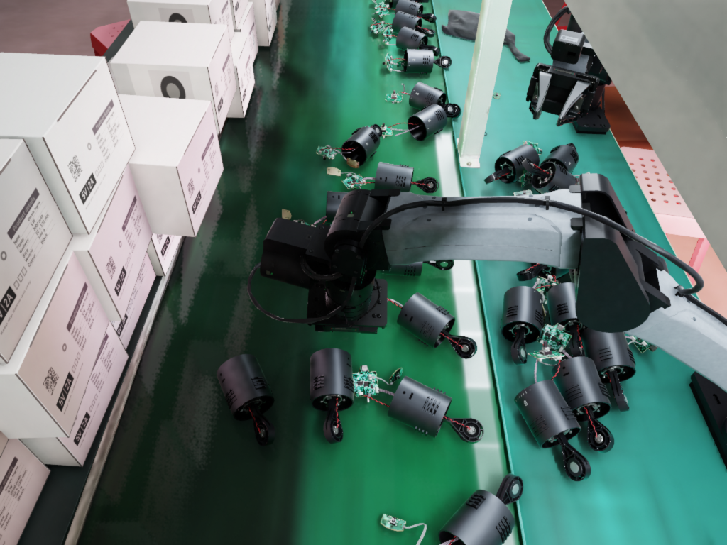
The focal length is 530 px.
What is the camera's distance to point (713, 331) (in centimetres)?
51.8

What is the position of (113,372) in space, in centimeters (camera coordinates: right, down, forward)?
(-32.7, 13.1, 69.8)

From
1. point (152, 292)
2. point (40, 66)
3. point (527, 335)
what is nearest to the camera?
point (40, 66)

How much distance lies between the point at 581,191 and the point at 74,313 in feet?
1.679

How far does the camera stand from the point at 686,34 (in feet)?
0.857

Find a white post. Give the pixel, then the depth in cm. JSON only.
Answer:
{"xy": [490, 52], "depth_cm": 91.4}

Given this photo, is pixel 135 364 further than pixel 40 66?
Yes

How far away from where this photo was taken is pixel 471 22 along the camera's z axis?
4.947ft

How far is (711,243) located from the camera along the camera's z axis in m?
0.236

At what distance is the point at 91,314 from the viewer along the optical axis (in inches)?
23.01

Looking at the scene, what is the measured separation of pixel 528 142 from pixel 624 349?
519mm

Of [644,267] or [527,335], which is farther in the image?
[527,335]

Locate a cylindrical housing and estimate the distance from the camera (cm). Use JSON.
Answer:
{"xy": [432, 409], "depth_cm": 64.5}

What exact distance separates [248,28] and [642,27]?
114.1 cm

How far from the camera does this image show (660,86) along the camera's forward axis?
28.2 cm

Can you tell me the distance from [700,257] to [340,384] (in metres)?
1.280

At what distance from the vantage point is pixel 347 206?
54.4 centimetres

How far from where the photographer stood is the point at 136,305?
774 millimetres

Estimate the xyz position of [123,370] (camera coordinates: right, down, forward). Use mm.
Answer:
(-326, 134, 724)

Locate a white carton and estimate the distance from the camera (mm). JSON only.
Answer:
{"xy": [66, 329], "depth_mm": 530}
